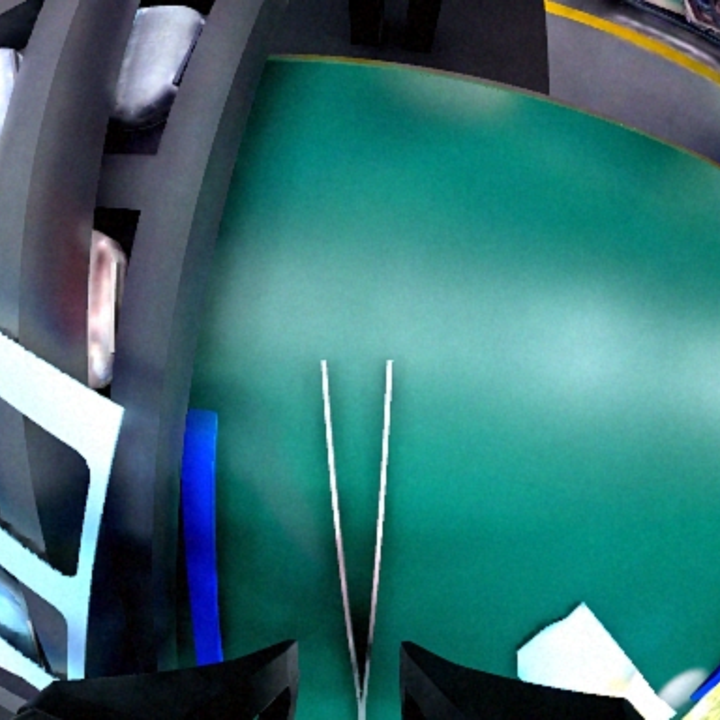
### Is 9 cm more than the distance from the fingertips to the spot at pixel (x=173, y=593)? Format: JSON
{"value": true}

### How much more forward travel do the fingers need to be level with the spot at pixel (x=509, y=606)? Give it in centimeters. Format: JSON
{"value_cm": 1.6}

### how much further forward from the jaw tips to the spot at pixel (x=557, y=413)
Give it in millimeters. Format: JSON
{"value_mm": 6}

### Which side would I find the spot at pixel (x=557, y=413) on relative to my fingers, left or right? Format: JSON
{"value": "right"}

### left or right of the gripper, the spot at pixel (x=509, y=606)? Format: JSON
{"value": "right"}

